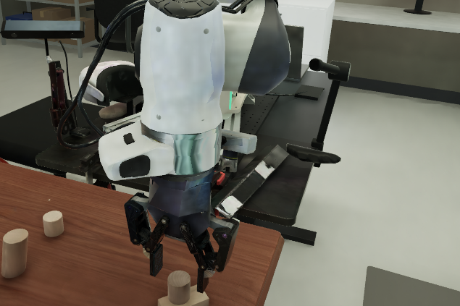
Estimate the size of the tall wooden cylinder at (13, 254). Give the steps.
True span ≈ 6.6 cm
Endpoints: (13, 277), (15, 229)
Span in pixels = √((15 − 13)² + (277 − 229)²) = 48 px
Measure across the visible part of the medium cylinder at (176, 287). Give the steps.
True span ≈ 2.8 cm
Endpoints: (168, 287), (190, 287)
Span in pixels = 190 − 168 = 22 px
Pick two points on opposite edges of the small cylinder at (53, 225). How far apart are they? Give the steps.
True span ≈ 3.9 cm
Endpoints: (51, 211), (55, 236)
Span in pixels = √((55 − 51)² + (236 − 211)²) = 25 px
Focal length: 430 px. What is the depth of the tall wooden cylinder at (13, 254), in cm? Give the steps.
Distance = focal length × true span ÷ span in pixels = 430 × 6.6 ÷ 48 = 59.1 cm
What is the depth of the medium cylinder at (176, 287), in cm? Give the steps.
Distance = focal length × true span ÷ span in pixels = 430 × 2.8 ÷ 22 = 54.7 cm
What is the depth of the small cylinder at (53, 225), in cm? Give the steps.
Distance = focal length × true span ÷ span in pixels = 430 × 3.9 ÷ 25 = 67.1 cm
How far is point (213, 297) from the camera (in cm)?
57.8
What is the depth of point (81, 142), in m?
1.055
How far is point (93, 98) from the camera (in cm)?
108.2
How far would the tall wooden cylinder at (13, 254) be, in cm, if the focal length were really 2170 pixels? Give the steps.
Distance = focal length × true span ÷ span in pixels = 2170 × 6.6 ÷ 48 = 298.4 cm
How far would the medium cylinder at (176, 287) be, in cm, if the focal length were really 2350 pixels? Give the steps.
Distance = focal length × true span ÷ span in pixels = 2350 × 2.8 ÷ 22 = 299.1 cm
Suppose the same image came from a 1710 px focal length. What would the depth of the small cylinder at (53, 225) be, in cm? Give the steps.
Distance = focal length × true span ÷ span in pixels = 1710 × 3.9 ÷ 25 = 266.8 cm
